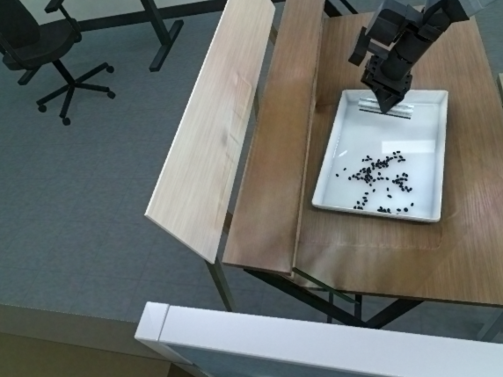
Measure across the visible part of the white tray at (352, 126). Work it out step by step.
Physical size ≈ 25.8 cm
Opposite edges: (326, 149), (443, 156)
Apparent size = √((443 - 326)² + (156 - 149)²) = 117 px
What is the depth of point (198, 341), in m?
0.46
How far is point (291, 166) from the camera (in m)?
0.79
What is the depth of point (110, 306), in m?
1.71
